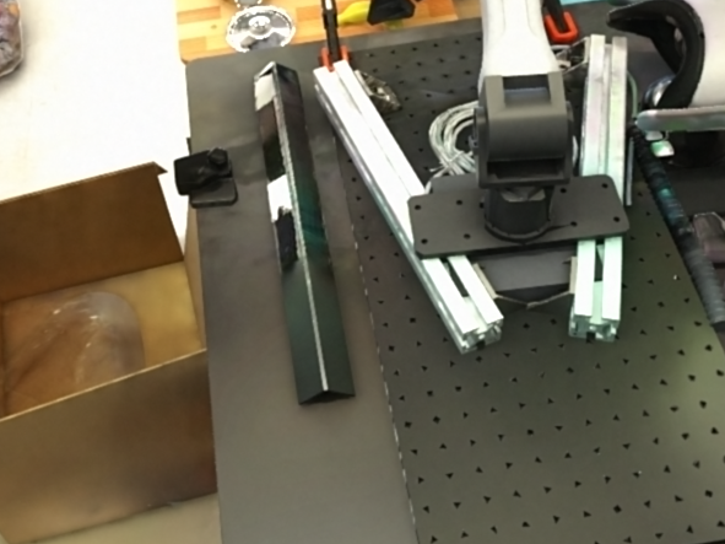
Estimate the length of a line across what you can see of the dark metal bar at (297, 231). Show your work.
Physical size ≈ 5.2 cm
Opposite edges: (274, 235), (324, 227)
Size in pixels = √((324 - 274)² + (235 - 227)²) = 51 px
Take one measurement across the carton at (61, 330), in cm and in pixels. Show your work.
Physical size ≈ 52.9 cm
Opposite edges: (50, 186), (77, 529)
Size in pixels = √((77 - 50)² + (529 - 186)²) = 344 px
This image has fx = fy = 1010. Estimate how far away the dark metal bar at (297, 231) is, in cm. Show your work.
Distance = focal length × physical size / size in pixels = 1010 × 5.2 / 51 = 103.0 cm
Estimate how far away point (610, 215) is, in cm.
94.7
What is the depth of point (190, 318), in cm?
181.4
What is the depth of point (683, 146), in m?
1.038
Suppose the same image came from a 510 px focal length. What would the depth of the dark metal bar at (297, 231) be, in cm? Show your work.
Distance = focal length × physical size / size in pixels = 510 × 5.2 / 51 = 52.0 cm
